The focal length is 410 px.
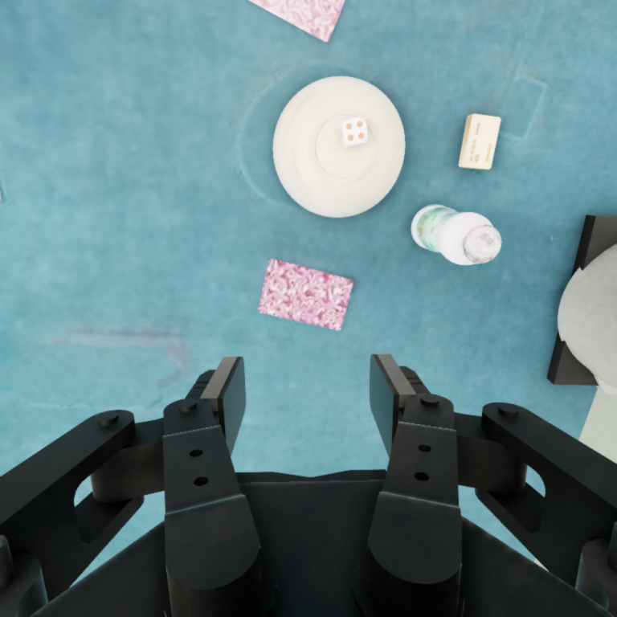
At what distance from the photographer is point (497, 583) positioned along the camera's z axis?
2.27 inches

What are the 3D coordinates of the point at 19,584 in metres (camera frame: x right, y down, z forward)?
(-0.047, 0.044, 0.066)

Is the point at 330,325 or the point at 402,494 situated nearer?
the point at 402,494

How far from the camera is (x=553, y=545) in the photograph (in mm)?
84

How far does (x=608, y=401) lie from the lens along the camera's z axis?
4.200 feet

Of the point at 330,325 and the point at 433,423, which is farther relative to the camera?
the point at 330,325

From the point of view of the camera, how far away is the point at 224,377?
13.0 centimetres

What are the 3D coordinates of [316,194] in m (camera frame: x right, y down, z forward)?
(0.007, -0.092, 0.330)

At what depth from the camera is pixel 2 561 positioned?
0.211ft

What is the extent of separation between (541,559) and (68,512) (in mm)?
99

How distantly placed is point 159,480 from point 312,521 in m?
0.052

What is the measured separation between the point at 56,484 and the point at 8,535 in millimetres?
11

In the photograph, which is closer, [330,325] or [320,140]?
[320,140]

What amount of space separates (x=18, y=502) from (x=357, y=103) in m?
0.309

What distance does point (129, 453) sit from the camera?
100 millimetres

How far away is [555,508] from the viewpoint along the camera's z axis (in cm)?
8.3

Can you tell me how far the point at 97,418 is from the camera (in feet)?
0.329

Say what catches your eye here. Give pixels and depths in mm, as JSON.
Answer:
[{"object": "pink patterned card", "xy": [298, 282], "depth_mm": 398}, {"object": "white die", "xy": [351, 133], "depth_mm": 290}, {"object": "cream bowl", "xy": [324, 188], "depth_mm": 324}, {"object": "white bottle", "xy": [438, 222], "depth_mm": 328}, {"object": "cream eraser block", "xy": [477, 128], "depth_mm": 345}]
